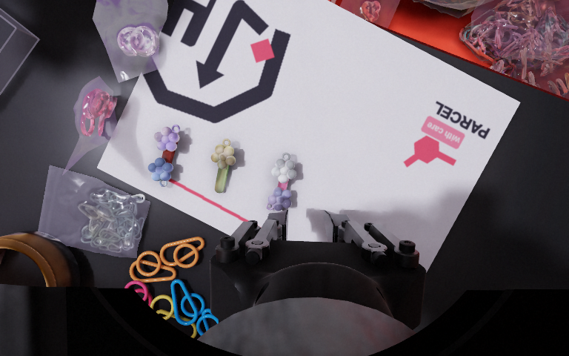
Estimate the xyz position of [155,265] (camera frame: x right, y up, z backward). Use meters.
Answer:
(-0.125, -0.085, -0.279)

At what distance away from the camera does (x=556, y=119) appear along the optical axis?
27.1cm

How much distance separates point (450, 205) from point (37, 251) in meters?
0.38

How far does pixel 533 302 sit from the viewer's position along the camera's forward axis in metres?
0.01

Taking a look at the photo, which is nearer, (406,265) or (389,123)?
(406,265)

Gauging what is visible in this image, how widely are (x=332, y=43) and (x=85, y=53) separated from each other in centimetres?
23.4

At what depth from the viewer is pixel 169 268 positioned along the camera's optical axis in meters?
0.28

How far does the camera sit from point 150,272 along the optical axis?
276 mm

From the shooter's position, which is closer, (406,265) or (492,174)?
(406,265)

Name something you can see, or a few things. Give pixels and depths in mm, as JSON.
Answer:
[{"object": "flower charm", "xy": [280, 195], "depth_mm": 261}]

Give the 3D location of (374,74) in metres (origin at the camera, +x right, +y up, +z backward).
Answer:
(0.084, 0.097, -0.268)

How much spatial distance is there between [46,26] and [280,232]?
0.986ft

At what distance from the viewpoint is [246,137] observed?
0.27 metres

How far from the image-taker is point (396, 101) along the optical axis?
0.27 metres

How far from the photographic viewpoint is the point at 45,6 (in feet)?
0.88

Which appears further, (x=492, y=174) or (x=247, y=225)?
(x=492, y=174)

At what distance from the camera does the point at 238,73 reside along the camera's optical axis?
0.27 meters

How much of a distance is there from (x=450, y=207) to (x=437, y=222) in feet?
0.06
